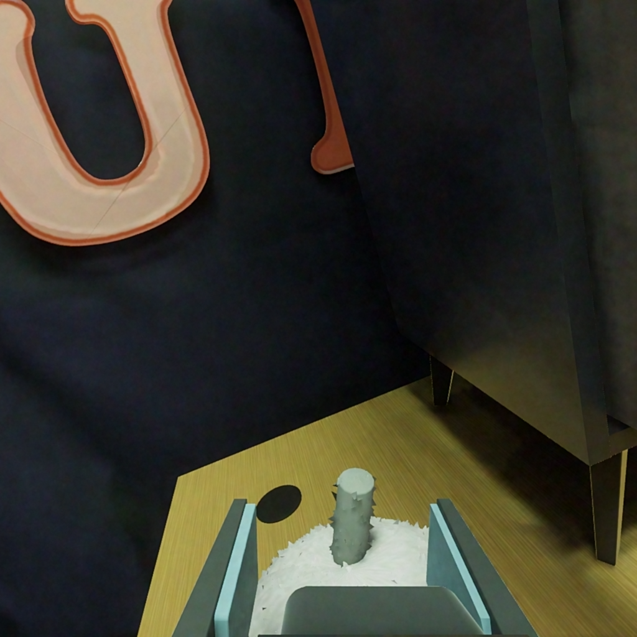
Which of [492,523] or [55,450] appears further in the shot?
[55,450]

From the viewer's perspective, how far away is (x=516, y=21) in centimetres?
17.8

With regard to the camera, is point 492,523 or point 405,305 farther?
point 405,305

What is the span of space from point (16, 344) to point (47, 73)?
379 millimetres

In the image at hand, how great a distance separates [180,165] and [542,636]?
59.4cm

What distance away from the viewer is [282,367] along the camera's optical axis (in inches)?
25.57

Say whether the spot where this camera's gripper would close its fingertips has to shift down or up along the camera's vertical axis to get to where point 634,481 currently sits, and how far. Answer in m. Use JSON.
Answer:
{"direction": "down", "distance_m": 0.075}

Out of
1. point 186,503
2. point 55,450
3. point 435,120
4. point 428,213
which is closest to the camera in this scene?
point 435,120

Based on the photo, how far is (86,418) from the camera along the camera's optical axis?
637 millimetres

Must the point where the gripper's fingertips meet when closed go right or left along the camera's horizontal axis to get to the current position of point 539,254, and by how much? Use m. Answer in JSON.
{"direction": "right", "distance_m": 0.117}

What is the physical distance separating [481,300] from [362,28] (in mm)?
254

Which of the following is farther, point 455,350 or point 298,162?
point 298,162

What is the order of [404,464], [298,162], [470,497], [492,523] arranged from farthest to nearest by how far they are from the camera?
[298,162] > [404,464] > [470,497] > [492,523]

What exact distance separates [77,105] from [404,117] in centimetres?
45.3

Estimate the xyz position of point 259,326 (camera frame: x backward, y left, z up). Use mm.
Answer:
(-619, 95, -14)

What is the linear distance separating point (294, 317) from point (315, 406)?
0.553 feet

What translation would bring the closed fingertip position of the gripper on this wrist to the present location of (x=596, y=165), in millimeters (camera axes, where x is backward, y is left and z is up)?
(-68, -131, 148)

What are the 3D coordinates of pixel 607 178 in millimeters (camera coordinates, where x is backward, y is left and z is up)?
(-189, -142, 69)

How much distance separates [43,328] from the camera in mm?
566

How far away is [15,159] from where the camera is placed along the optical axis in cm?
48.0

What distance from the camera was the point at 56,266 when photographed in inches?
21.72

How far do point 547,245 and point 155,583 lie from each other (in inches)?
18.98

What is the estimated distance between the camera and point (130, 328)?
580mm

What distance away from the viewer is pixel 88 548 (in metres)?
0.627

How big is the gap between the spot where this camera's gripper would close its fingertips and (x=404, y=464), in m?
0.365

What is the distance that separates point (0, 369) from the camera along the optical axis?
593mm

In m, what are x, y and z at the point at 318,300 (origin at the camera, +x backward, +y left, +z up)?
(-0.643, 0.001, 0.030)
